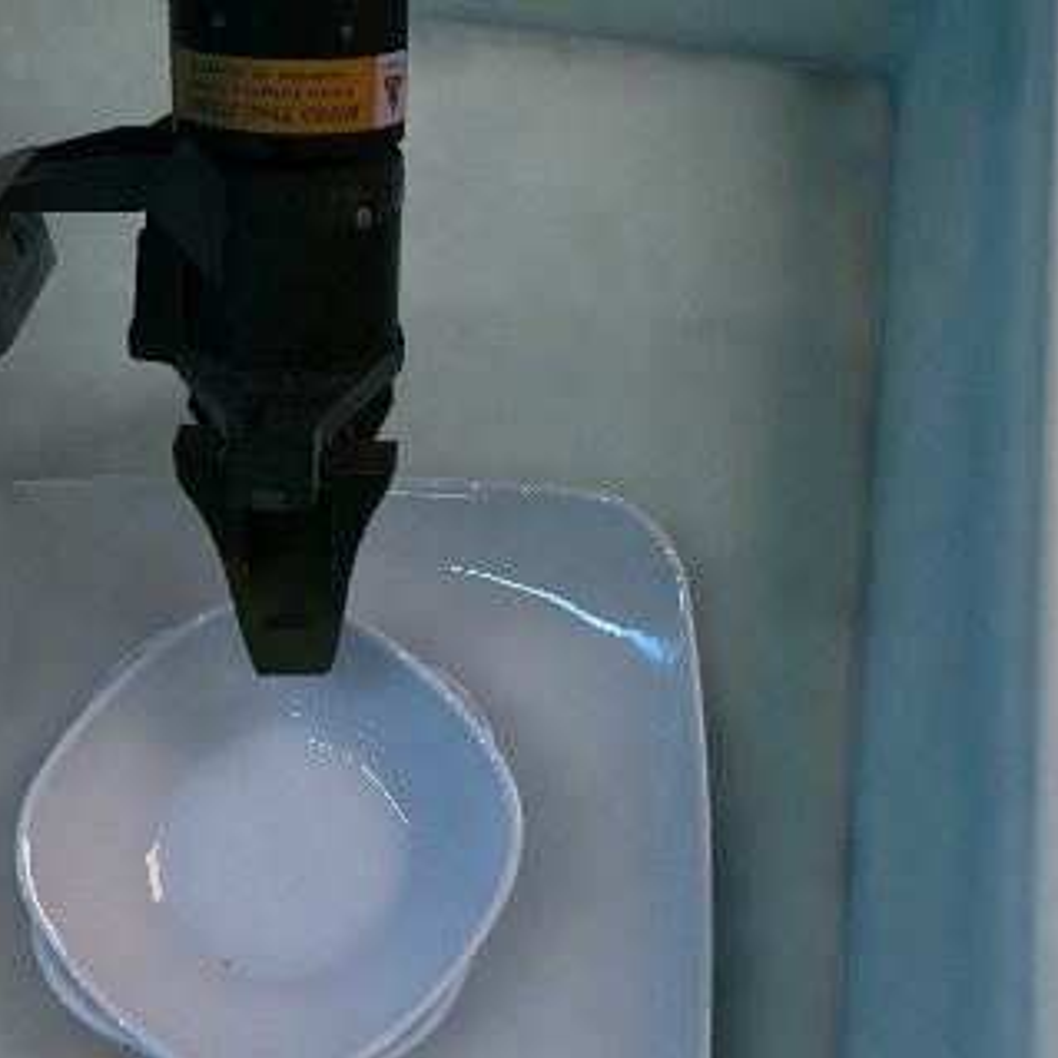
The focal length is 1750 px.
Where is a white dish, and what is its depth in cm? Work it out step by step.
Pixel: (190, 820)
Edges: (103, 1014), (437, 680)
Apparent size = √((437 - 103)² + (1014 - 680)²) = 472 px
Real size ≈ 12.8 cm
Distance = focal length · real size / apparent size = 1750 · 12.8 / 472 = 47.5 cm
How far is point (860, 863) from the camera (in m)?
0.513
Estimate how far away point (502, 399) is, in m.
0.572
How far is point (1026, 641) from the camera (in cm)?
40.8
